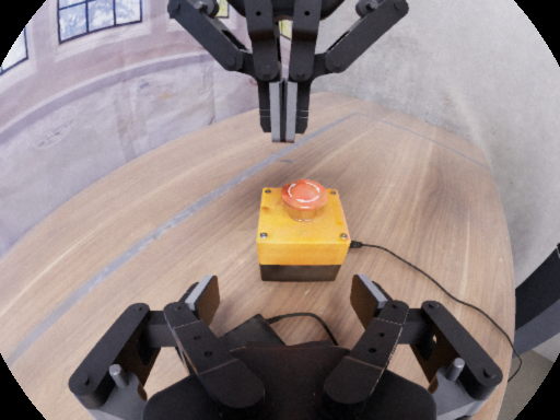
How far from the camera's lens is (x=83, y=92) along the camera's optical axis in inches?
9.33

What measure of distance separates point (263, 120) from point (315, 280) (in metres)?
0.157

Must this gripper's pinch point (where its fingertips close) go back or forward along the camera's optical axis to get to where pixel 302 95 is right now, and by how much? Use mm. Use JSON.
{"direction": "back", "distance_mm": 29}

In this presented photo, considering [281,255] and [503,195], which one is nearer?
[281,255]

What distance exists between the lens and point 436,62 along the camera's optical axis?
505 mm

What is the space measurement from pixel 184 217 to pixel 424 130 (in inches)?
29.15

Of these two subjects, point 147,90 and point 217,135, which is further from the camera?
point 217,135

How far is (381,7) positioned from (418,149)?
0.500 metres

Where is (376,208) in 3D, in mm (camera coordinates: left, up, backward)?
(-139, 2, -291)

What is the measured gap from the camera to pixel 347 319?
177 millimetres

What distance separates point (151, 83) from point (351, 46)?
449 mm

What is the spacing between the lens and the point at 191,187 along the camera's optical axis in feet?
1.067

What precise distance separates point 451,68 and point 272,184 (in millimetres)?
790

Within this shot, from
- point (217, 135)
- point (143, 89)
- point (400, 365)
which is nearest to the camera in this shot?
point (400, 365)

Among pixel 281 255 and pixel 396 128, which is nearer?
pixel 281 255

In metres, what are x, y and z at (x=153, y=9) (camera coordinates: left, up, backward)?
(0.253, 0.403, -0.245)

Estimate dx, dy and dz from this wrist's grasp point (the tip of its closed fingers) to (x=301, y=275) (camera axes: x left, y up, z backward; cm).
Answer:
(-1.7, -1.2, -6.4)

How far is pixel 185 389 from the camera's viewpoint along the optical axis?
0.042 m

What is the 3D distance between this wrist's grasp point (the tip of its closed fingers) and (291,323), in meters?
0.068

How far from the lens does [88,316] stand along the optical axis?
155mm

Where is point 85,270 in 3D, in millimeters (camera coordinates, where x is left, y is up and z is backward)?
(258, -81, -198)

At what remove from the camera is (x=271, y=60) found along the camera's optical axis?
9.0 cm

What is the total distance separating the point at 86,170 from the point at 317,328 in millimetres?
500

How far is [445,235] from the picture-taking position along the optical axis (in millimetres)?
249

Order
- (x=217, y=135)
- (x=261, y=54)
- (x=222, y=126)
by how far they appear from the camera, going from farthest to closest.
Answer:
(x=222, y=126), (x=217, y=135), (x=261, y=54)

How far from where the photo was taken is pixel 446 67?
19.26 inches

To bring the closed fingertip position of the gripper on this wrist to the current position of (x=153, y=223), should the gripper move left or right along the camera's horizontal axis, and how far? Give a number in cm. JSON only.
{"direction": "left", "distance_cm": 17.9}
